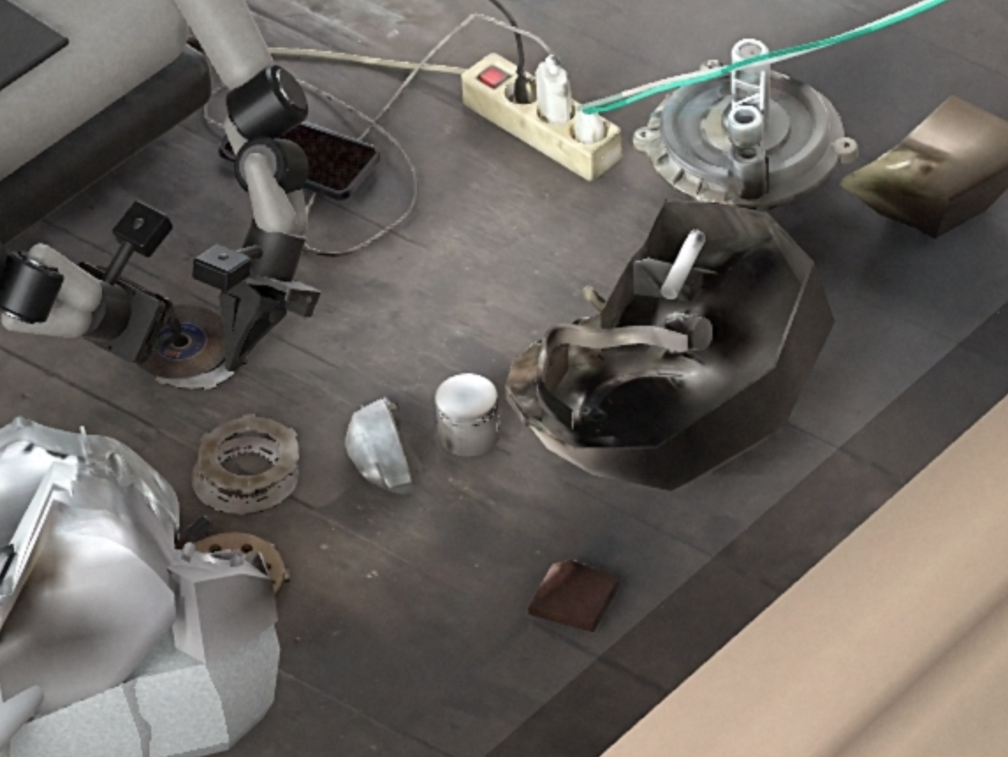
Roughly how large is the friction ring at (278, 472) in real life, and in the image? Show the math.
Physical span ≈ 9.5 cm
Edges: (199, 454), (298, 454)
Span in pixels = 298 - 199 = 99 px
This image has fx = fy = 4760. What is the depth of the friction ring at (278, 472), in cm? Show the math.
Distance from the camera = focal length × physical span / span in pixels = 4760 × 9.5 / 99 = 456.8 cm
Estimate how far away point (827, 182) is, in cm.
479.1
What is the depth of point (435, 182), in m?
4.80
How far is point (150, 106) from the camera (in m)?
4.75
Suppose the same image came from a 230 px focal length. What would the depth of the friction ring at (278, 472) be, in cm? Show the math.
Distance from the camera = focal length × physical span / span in pixels = 230 × 9.5 / 99 = 22.1 cm
